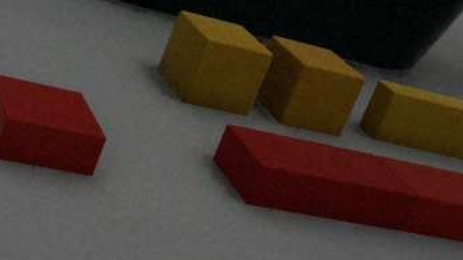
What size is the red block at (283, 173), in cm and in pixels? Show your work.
Real size ≈ 6.5 cm
Opposite edges: (212, 158), (414, 201)
Size in the image = sqrt((414 - 212)^2 + (201 - 158)^2) = 207 px
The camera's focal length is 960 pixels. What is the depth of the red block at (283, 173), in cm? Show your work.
Distance from the camera = focal length * real size / size in the image = 960 * 6.5 / 207 = 30.1 cm
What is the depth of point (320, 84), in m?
0.366
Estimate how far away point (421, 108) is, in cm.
39.1
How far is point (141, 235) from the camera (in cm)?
24.6
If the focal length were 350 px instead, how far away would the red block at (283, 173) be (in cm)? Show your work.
Distance from the camera = focal length * real size / size in the image = 350 * 6.5 / 207 = 11.0 cm
